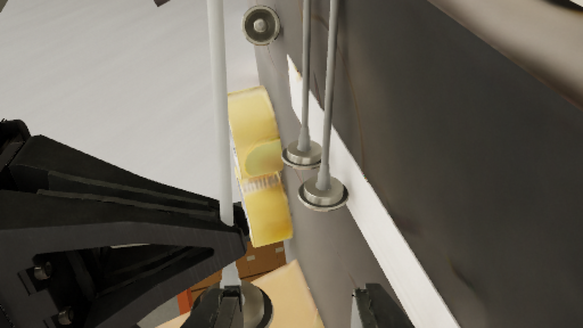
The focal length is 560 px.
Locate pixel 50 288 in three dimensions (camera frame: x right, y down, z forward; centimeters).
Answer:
(-7.7, 4.0, 17.9)

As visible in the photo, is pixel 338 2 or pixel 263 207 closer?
pixel 338 2

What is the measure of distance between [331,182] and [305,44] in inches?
3.42

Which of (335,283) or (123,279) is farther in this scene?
(335,283)

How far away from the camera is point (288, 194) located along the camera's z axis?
0.664 metres

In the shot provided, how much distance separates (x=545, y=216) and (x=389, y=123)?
0.113 m

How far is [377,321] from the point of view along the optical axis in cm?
8.0

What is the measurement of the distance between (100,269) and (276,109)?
407mm

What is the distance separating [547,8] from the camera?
17.5 cm

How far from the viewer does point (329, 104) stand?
1.034ft

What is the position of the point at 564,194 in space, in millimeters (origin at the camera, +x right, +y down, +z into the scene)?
(68, 8, 141)

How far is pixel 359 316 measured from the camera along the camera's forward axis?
8.3cm

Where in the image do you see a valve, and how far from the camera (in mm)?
[256, 29], 459 mm

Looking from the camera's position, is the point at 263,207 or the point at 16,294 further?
the point at 263,207

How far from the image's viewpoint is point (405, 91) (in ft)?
0.749

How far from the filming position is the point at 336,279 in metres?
0.484

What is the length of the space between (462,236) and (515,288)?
3.3 cm

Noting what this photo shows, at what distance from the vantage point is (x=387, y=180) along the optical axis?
279 millimetres
